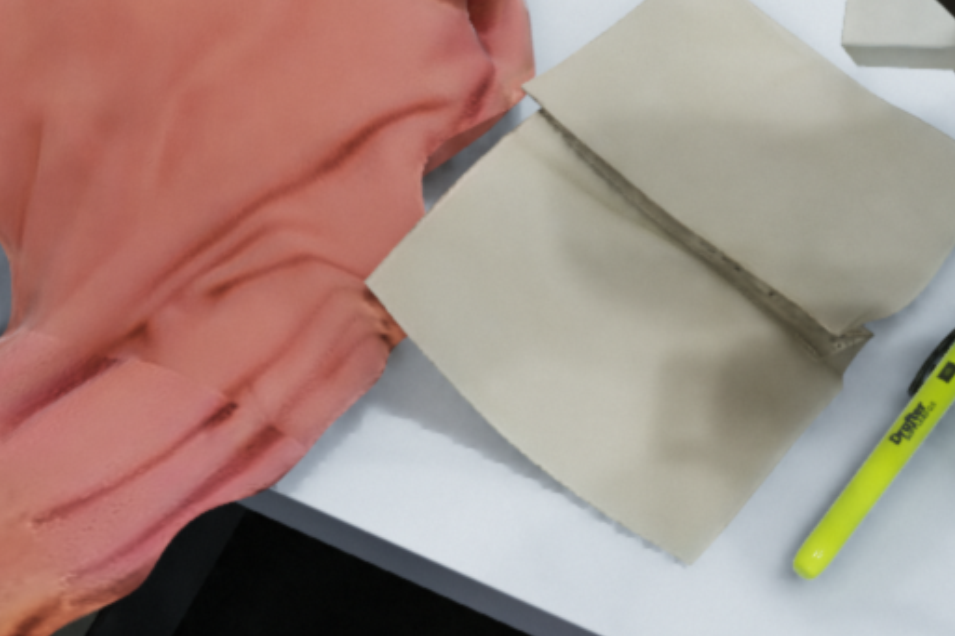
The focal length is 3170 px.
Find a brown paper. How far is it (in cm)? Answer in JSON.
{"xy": [548, 272], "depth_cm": 121.4}
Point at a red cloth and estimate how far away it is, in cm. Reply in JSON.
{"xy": [201, 348], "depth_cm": 116.3}
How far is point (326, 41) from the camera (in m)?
1.22
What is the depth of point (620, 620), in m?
1.15
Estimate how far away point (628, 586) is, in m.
1.15
